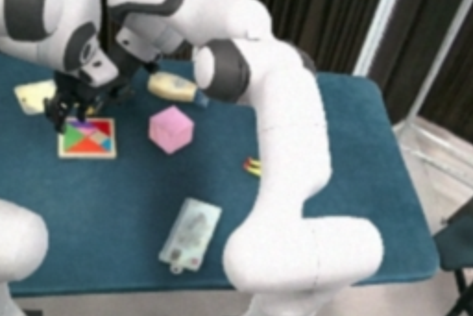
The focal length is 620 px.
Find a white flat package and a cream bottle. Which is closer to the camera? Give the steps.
White flat package: pixel (185, 241), depth ≈ 132.6 cm
Cream bottle: pixel (156, 82), depth ≈ 155.8 cm
Depths: 132.6 < 155.8
Closer to the camera: white flat package
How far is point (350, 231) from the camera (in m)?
0.954
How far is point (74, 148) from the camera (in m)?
1.401
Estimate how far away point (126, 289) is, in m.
1.242
